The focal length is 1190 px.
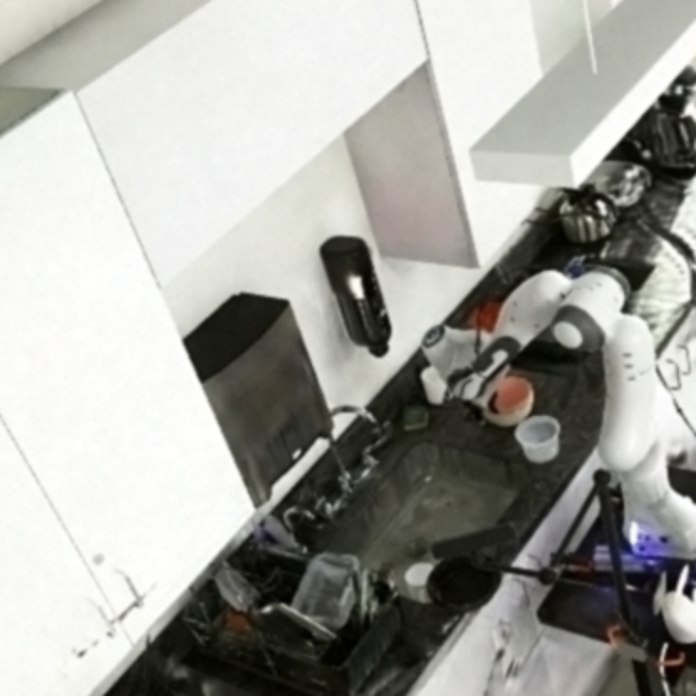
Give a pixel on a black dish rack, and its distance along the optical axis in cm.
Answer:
(244, 655), 282.7 cm

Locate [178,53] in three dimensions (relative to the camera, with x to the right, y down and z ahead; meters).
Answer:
(-0.306, -0.530, 2.207)

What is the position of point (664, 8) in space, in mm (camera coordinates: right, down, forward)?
(422, -451, 1621)

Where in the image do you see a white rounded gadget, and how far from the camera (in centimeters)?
[681, 623], 263.7 centimeters

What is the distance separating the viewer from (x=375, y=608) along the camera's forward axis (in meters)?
2.623

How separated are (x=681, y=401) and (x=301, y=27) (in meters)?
1.814

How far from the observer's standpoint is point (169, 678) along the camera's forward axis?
2859mm

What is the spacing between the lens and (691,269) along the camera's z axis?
143.67 inches

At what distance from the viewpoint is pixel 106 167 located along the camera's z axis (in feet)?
6.942

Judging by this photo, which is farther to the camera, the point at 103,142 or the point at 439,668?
the point at 439,668

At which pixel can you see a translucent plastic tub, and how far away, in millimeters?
(534,430), 3185 millimeters

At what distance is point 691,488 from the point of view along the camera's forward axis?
3.072 meters

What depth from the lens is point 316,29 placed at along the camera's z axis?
2.492 metres

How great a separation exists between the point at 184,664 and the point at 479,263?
126.5 cm

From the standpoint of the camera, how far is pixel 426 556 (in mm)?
3175

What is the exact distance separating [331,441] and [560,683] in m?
0.956

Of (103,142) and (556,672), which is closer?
(103,142)

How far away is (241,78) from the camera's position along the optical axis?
2341mm

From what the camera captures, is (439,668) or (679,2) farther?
(439,668)

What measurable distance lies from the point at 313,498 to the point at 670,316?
119.0cm
